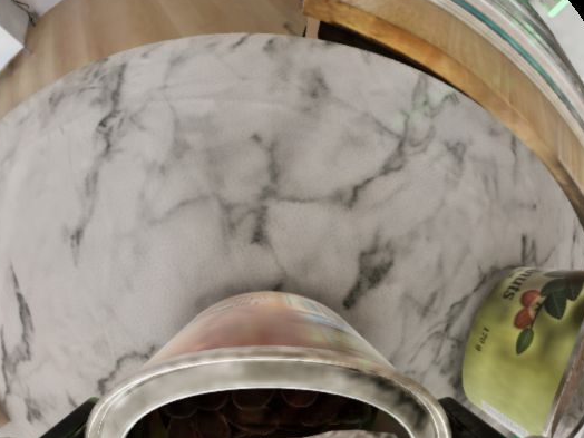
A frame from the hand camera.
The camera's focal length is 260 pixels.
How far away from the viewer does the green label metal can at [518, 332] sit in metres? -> about 0.072 m
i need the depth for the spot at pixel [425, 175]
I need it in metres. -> about 0.108 m
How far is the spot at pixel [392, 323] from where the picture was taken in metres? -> about 0.099 m
